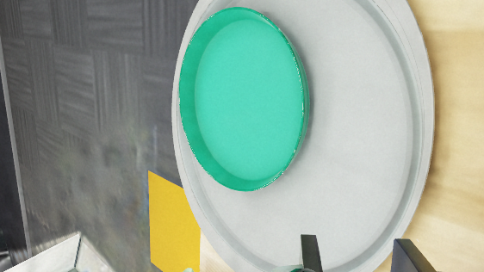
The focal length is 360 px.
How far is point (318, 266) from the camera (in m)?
0.13
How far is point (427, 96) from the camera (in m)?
0.25
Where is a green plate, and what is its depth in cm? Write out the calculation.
Pixel: (235, 59)
Opposite edges: (237, 7), (250, 191)
Apparent size = √((250 − 237)² + (191 − 7)²) = 184 px
Actual size ≈ 18.4 cm
Depth = focal length × actual size / apparent size = 360 × 18.4 / 184 = 36.0 cm
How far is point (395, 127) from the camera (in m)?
0.28
